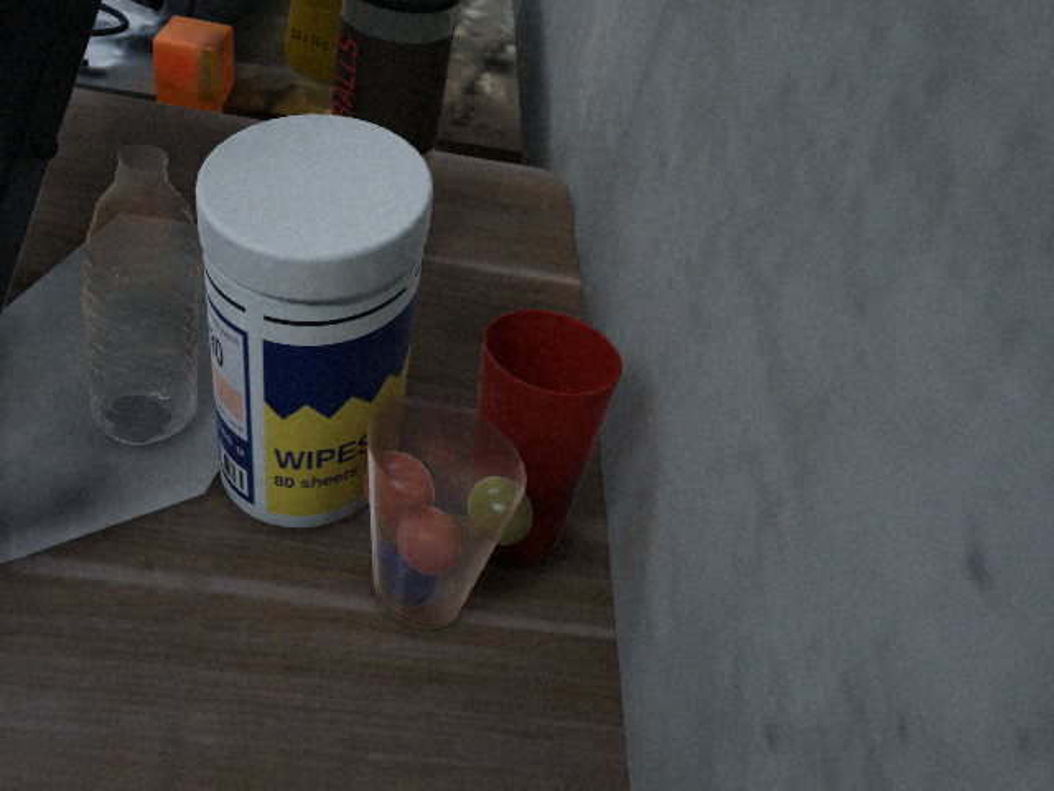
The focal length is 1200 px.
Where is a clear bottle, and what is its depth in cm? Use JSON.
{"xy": [132, 218], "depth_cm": 61.9}
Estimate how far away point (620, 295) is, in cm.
81.0
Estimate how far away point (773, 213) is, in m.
0.523
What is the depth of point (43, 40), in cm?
54.3
